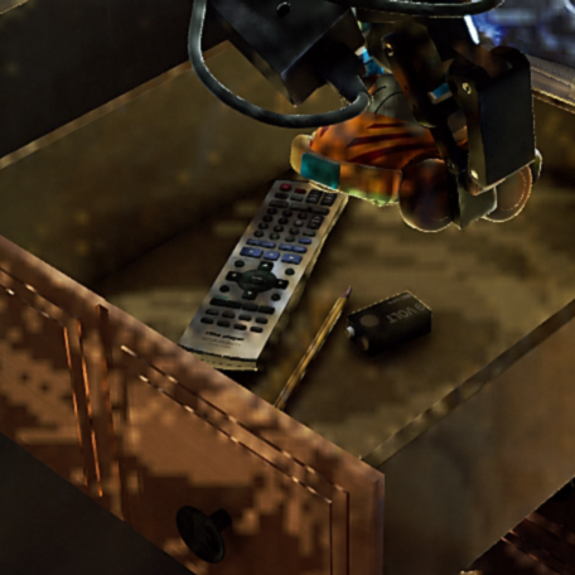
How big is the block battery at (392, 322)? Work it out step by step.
Real span ≈ 4.9 cm
Edge pixels: (350, 340), (428, 307)
Span in the image = √((428 - 350)² + (340 - 307)²) = 85 px
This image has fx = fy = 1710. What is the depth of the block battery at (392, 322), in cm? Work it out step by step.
Depth = focal length × real span / span in the image = 1710 × 4.9 / 85 = 98.6 cm
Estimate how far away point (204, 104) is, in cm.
107.3
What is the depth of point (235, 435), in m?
0.788
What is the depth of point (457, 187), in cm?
76.5
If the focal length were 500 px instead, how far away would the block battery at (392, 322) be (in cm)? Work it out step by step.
Depth = focal length × real span / span in the image = 500 × 4.9 / 85 = 28.8 cm
